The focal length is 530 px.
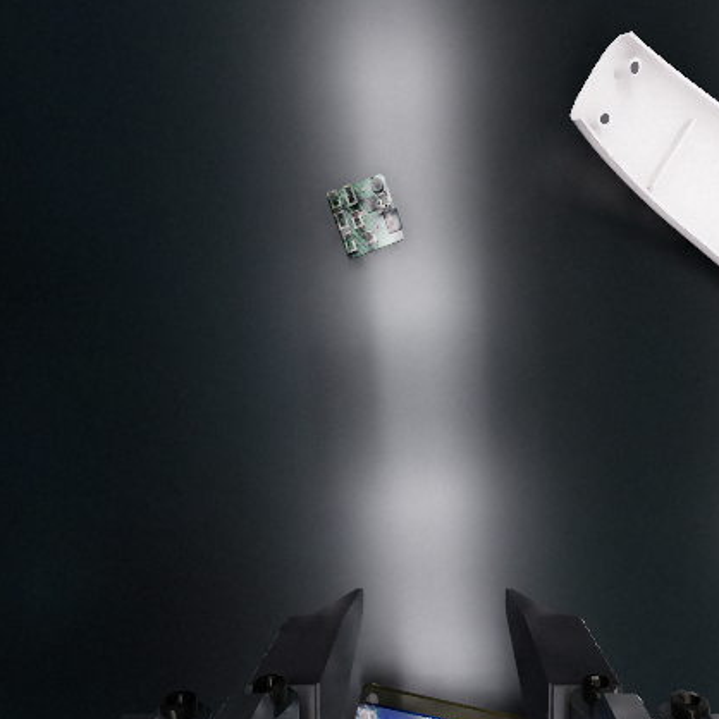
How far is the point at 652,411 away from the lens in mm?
188

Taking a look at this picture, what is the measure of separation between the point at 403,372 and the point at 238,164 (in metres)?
0.100

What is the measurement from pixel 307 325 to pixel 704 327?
153mm

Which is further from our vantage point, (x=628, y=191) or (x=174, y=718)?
(x=628, y=191)

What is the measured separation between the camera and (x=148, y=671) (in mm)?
213

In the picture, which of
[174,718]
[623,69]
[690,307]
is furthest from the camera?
[690,307]

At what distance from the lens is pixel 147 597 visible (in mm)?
214

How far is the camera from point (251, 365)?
21.1cm

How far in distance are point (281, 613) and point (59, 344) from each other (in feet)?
0.441

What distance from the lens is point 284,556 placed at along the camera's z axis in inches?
8.15

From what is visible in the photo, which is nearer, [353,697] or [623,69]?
[623,69]

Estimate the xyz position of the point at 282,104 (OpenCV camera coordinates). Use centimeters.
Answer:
(-2.7, -9.4, 21.3)

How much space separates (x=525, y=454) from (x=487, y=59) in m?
0.149

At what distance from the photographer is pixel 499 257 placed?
0.653 ft

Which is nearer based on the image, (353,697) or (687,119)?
(687,119)

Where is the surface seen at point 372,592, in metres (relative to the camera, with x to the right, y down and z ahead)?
(0.006, 0.092, 0.202)

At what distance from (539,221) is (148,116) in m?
0.152

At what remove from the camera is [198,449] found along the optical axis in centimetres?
21.3

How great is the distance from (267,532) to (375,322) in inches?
3.63

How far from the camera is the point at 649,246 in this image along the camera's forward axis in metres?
0.191

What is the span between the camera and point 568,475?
0.192 meters

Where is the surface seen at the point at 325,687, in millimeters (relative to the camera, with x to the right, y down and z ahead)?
(-6, 60, 93)

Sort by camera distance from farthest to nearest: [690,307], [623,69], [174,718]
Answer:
[690,307] → [623,69] → [174,718]
